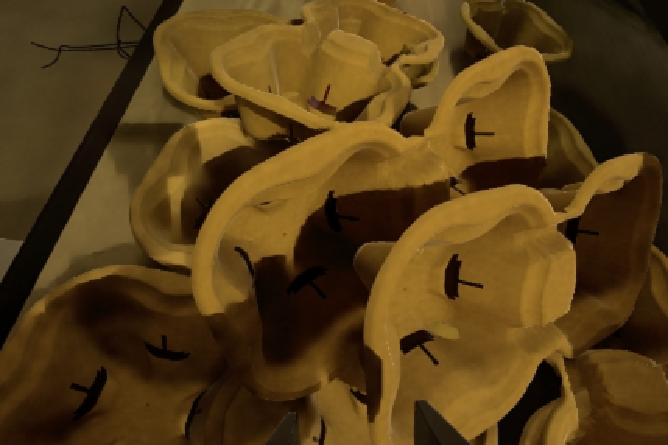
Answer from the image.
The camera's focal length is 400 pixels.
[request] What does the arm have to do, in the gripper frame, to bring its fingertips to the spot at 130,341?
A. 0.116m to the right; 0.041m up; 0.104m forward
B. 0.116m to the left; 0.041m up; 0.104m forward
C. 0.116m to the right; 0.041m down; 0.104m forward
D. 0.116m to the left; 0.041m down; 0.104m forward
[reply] D. 0.116m to the left; 0.041m down; 0.104m forward
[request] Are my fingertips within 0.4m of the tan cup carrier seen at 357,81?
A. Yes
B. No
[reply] A. Yes
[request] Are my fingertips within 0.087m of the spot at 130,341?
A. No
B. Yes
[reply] A. No
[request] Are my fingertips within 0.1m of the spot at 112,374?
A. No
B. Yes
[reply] A. No
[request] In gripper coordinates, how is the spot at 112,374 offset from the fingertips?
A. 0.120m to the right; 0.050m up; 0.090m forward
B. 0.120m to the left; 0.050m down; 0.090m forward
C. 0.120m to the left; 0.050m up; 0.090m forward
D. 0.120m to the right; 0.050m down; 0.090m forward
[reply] B. 0.120m to the left; 0.050m down; 0.090m forward
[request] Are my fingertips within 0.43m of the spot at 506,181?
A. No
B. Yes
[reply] B. Yes
